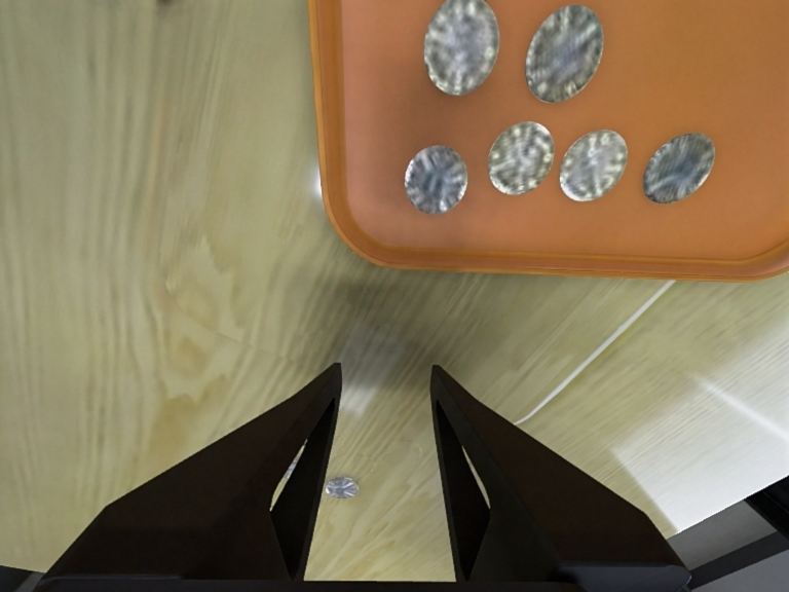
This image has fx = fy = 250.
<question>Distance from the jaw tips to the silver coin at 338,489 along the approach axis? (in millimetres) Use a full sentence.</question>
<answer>Projected onto the approach axis, the distance from the fingertips to the silver coin at 338,489 comes to 25 millimetres.</answer>
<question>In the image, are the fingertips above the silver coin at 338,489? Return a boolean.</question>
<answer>True.</answer>
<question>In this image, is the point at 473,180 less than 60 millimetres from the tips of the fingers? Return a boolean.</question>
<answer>False</answer>
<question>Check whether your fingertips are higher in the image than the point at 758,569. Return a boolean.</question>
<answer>True.</answer>
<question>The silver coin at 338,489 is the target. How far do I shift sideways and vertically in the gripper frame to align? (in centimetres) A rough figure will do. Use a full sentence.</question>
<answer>The sideways and vertical offset from the gripper's axis to the silver coin at 338,489 is 4 centimetres left and 13 centimetres down.</answer>
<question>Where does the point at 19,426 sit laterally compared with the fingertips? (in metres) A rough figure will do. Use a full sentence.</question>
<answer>To line the gripper up with the point at 19,426, it needs to move 0.24 metres left.</answer>
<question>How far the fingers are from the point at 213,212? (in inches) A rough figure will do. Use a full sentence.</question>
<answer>Distance from the claw tips to the point at 213,212 is estimated at 4 inches.</answer>
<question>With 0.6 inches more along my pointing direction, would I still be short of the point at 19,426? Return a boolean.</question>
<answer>True</answer>
